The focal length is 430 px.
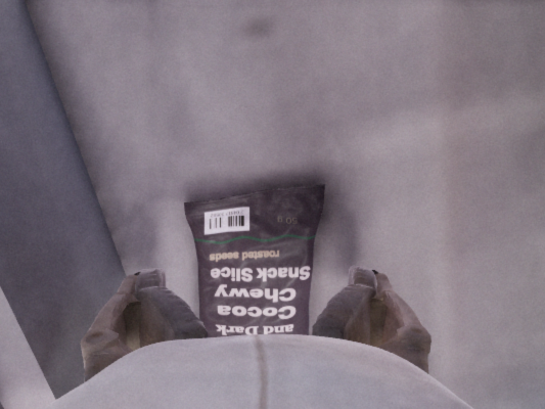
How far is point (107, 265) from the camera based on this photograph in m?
0.20

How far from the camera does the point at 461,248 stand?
22.0 cm

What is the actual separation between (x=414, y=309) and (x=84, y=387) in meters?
0.20

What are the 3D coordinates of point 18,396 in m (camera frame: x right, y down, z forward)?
(-0.083, 0.063, 0.138)

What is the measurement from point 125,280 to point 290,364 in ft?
0.37

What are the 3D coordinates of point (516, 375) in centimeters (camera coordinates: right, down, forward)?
(14.2, 10.0, 25.1)

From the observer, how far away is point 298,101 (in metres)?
0.19

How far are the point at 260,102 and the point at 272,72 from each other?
0.01 metres

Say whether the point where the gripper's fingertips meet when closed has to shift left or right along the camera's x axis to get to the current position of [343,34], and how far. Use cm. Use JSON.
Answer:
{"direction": "right", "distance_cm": 3.8}

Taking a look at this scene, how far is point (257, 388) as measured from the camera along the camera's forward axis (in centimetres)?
6.7

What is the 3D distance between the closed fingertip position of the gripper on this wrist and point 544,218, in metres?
0.15

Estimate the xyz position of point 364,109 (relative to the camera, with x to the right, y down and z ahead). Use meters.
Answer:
(0.042, -0.043, 0.194)

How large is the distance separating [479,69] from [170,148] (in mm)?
143

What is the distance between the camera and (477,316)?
0.23 meters

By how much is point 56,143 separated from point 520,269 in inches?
9.18

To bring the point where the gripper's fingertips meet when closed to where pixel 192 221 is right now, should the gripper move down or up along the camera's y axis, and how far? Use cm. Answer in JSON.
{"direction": "up", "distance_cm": 3.0}

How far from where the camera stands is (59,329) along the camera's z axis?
5.87 inches

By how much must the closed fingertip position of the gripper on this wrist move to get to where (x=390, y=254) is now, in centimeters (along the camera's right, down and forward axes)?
(6.8, -1.3, 1.0)

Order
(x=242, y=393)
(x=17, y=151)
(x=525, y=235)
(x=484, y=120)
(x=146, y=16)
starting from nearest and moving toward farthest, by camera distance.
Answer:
(x=242, y=393), (x=17, y=151), (x=146, y=16), (x=484, y=120), (x=525, y=235)

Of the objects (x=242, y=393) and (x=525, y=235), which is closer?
(x=242, y=393)

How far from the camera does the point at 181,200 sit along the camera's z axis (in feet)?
0.67

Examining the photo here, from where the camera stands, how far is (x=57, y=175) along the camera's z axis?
17.0 centimetres

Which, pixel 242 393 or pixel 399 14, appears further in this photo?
pixel 399 14

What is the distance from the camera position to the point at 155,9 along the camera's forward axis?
175 millimetres

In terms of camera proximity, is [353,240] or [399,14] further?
[353,240]

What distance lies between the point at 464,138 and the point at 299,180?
0.08 metres

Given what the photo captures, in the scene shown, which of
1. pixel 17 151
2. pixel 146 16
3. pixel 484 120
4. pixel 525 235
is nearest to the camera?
pixel 17 151
